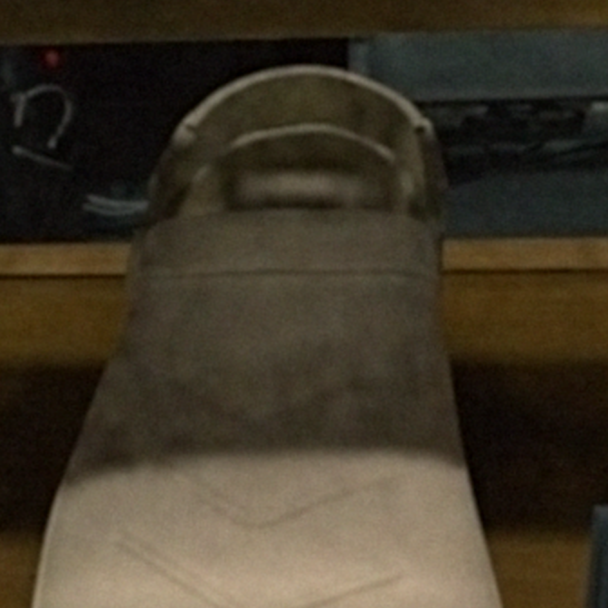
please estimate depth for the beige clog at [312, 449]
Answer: 180 mm
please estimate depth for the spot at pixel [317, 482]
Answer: 176 mm
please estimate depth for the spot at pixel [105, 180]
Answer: 2041 mm
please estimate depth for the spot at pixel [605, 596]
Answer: 96 mm
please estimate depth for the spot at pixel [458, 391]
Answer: 296 mm
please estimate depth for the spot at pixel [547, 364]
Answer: 306 mm
